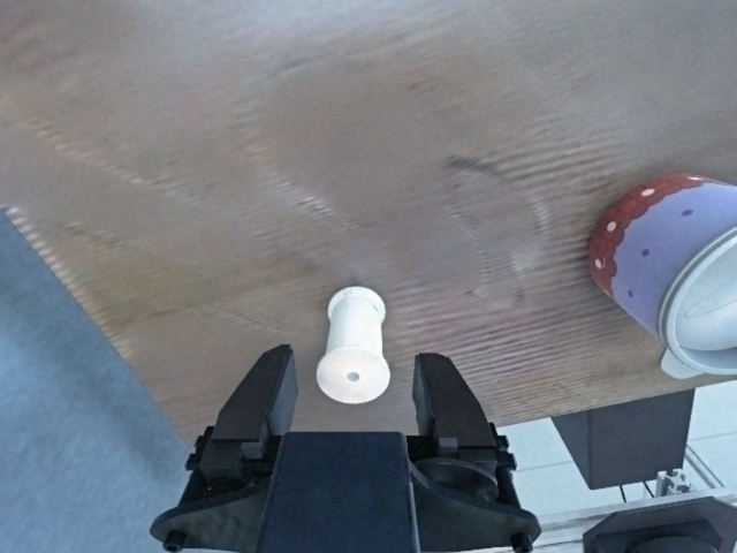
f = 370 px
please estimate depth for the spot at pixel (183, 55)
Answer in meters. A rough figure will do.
It's about 0.14 m away.
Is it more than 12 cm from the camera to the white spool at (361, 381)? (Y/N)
Y
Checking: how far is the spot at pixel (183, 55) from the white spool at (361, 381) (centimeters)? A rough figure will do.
roughly 15 cm
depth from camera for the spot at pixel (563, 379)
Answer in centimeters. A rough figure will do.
Around 22 cm.
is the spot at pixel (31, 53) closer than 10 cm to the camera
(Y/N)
N
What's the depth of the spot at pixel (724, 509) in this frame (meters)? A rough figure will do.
The depth is 0.29 m.
